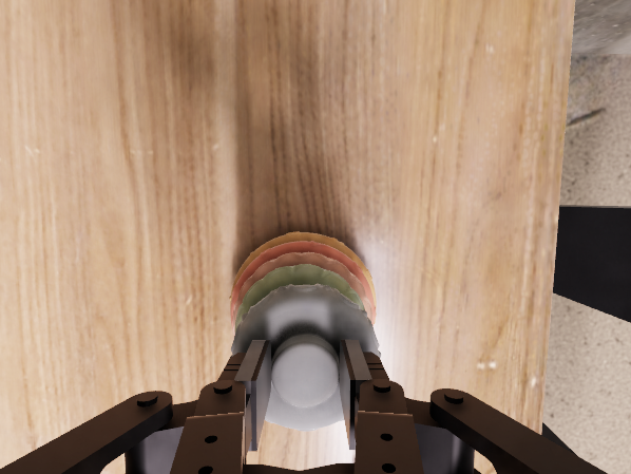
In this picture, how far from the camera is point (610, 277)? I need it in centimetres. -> About 49.7 cm
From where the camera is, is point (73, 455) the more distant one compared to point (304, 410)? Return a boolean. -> False
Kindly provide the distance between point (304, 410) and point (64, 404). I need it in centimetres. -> About 20.4 cm
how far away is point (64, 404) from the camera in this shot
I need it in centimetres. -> About 26.4 cm
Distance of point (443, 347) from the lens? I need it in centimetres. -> About 26.2 cm
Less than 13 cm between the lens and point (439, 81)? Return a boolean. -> False
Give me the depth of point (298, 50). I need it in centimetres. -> About 24.3 cm
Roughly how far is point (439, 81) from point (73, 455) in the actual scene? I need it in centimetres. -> About 25.4 cm
